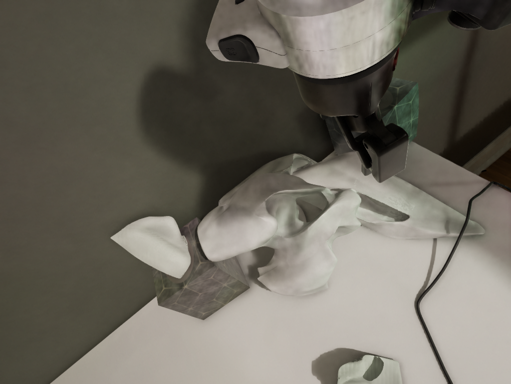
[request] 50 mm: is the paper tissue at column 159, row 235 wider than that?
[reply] yes
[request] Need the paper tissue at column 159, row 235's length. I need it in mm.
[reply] 116 mm
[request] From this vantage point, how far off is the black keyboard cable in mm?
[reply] 422 mm
